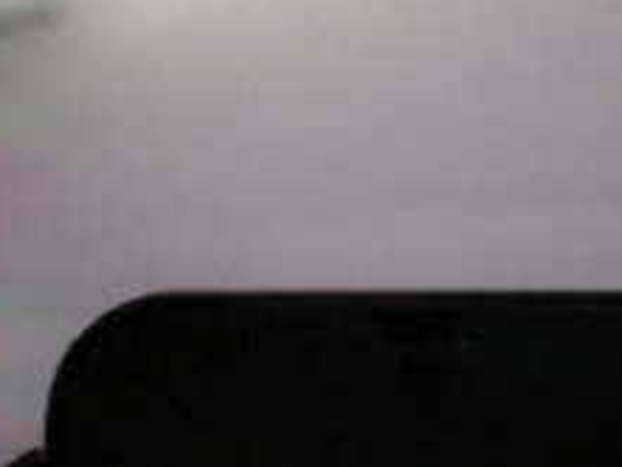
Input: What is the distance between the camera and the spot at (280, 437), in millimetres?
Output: 102 millimetres
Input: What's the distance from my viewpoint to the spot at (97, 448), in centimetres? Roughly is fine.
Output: 10 centimetres
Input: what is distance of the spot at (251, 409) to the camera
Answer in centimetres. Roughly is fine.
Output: 10 centimetres
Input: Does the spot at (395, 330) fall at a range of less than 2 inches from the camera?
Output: no
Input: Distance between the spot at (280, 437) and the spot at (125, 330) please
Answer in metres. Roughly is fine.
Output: 0.02 metres
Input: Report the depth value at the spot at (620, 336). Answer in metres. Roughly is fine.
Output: 0.10 metres
